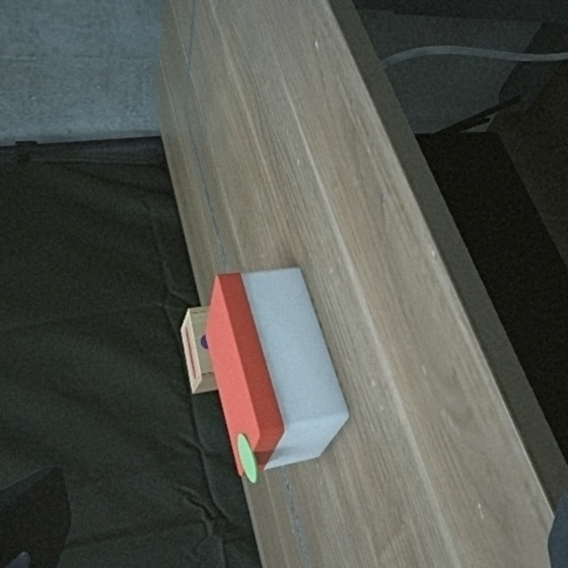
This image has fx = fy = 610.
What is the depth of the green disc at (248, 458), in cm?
52.5
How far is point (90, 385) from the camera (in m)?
0.997
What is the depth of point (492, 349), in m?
0.333
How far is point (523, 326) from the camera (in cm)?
128.2
